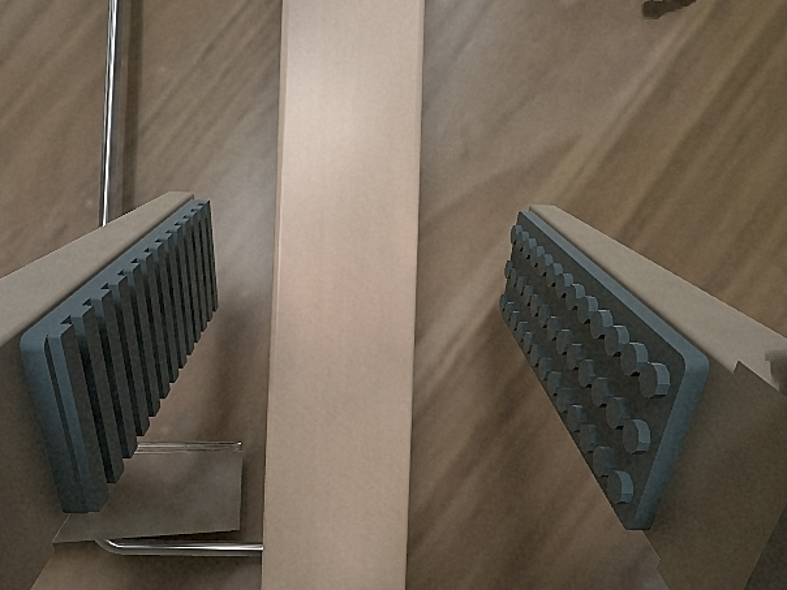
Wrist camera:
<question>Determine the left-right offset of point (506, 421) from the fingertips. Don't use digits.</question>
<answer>right by thirty-two millimetres</answer>
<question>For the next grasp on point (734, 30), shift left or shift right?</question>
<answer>right</answer>
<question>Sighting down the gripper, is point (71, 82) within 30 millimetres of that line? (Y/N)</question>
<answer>N</answer>
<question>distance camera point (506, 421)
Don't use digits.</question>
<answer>one hundred twenty-three millimetres</answer>
